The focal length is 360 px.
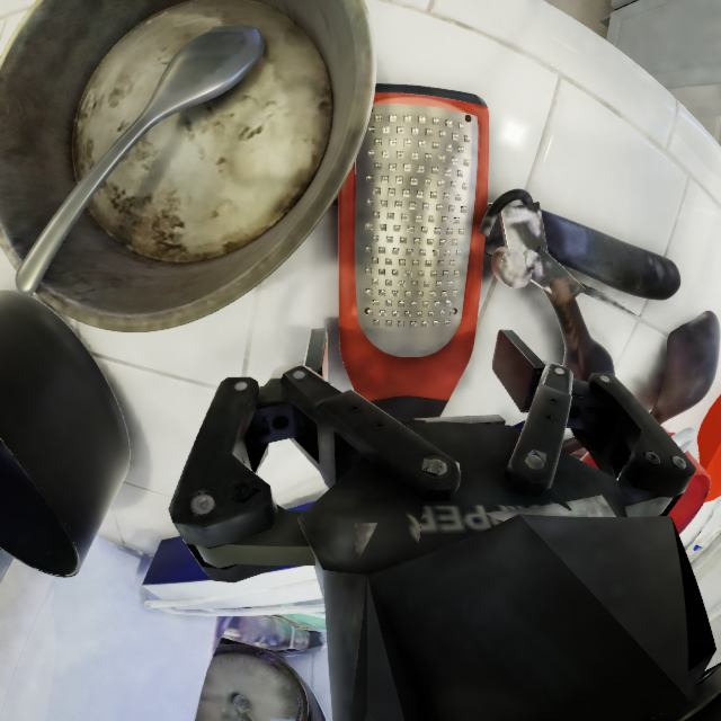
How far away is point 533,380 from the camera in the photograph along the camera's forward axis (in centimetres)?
12.9

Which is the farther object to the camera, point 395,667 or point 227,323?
point 227,323

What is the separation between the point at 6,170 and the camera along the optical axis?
0.086 m

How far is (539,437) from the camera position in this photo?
0.082 m

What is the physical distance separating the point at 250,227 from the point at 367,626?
0.513ft

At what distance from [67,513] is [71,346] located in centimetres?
9.3

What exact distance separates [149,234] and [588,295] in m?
0.236

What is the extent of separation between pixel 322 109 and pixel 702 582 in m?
0.911

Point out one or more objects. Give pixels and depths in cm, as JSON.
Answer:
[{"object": "spoon", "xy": [199, 72], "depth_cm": 10.2}, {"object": "red grater", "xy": [386, 379], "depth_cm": 18.1}, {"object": "black utensil", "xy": [548, 240], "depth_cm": 15.0}]

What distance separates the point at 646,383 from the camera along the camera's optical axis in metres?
0.207

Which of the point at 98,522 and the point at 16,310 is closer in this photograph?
the point at 16,310

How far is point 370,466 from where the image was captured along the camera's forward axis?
0.085m

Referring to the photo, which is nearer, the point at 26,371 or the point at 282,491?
the point at 26,371

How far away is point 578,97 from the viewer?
0.125m

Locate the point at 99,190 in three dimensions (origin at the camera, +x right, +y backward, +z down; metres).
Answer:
(-0.132, -0.135, -0.086)

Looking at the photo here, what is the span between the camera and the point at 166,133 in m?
0.127

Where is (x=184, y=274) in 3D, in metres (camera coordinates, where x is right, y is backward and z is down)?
(-0.078, -0.144, -0.038)

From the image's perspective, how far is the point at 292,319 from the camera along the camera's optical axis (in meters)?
0.176
